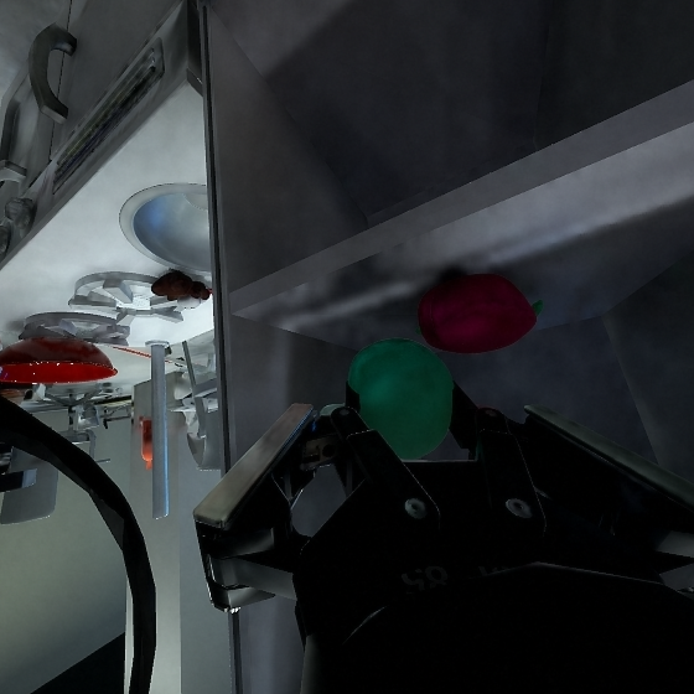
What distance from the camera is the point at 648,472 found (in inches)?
3.18

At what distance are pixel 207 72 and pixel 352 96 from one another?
146 millimetres

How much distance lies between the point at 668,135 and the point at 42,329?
699mm

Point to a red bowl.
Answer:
[14, 362]

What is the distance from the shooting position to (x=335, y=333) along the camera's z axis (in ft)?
0.706

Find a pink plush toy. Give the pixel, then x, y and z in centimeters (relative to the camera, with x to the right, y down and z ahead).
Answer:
(465,300), at (5.3, -2.1, 12.6)

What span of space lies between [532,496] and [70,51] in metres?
0.583

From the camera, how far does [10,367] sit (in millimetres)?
468

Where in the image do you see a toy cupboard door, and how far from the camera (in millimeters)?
(97, 60), 280 millimeters

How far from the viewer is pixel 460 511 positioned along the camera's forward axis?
0.247 ft

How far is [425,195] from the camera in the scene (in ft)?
1.352

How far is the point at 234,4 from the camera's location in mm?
207

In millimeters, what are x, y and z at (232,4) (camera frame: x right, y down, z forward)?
(-84, -251, 207)

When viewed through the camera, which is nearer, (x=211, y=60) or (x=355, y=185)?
(x=211, y=60)

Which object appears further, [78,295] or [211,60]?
[78,295]

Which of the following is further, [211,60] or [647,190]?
[211,60]

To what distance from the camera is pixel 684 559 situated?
0.069 m

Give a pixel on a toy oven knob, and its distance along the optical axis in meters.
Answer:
(20, 213), 0.307 meters

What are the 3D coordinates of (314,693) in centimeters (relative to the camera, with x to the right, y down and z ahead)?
(-0.5, 5.2, 4.2)

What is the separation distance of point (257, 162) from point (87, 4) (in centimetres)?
37.6

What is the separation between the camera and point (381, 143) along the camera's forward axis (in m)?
0.330
